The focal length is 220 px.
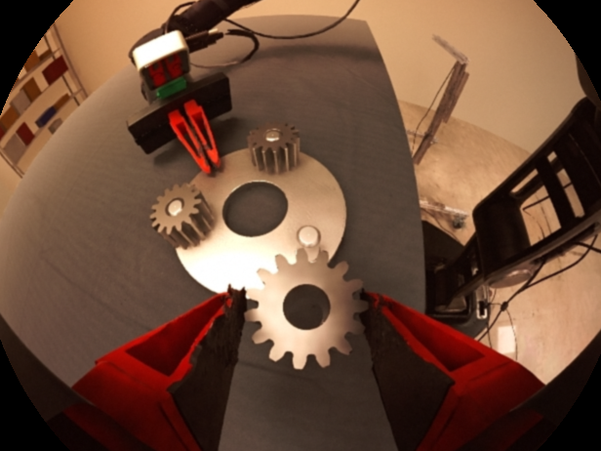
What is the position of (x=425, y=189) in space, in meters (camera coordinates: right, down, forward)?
(0.839, -0.241, 1.318)

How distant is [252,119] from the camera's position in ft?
0.768

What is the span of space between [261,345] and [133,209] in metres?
0.175

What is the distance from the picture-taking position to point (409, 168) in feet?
0.644

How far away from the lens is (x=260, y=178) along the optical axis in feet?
0.585

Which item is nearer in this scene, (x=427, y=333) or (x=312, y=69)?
(x=427, y=333)

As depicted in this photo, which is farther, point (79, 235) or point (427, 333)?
point (79, 235)

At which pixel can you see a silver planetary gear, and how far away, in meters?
(333, 327), 0.066 meters

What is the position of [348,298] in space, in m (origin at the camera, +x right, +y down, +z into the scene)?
(0.016, 0.024, 0.070)

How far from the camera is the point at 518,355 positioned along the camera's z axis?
729 millimetres

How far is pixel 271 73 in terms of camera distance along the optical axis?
0.303 metres

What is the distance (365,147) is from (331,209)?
0.091 metres

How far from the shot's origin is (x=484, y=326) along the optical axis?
1.944ft

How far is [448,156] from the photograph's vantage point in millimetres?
1499

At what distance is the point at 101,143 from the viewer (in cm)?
24.3

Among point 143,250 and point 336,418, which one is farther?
point 143,250

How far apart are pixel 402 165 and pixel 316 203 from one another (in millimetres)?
103

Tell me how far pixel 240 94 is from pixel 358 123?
6.70 inches
